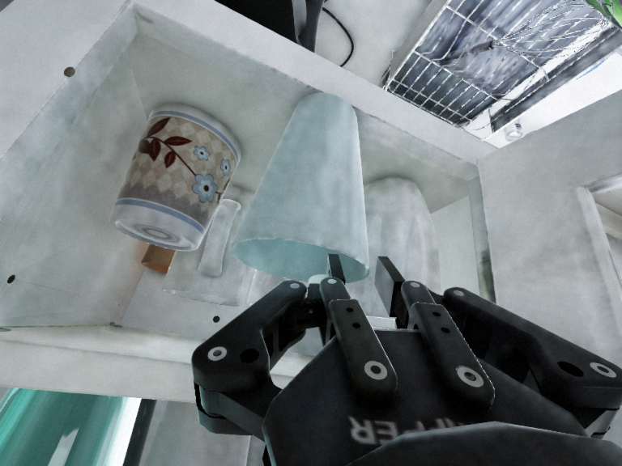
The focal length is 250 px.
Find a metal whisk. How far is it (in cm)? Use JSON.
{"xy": [472, 51], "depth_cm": 51.7}
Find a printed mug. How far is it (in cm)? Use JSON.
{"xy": [167, 162], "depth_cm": 20.2}
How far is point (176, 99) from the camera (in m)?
0.22
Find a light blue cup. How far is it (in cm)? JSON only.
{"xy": [316, 218], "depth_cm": 12.8}
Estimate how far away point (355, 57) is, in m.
0.65
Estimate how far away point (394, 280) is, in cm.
13.2
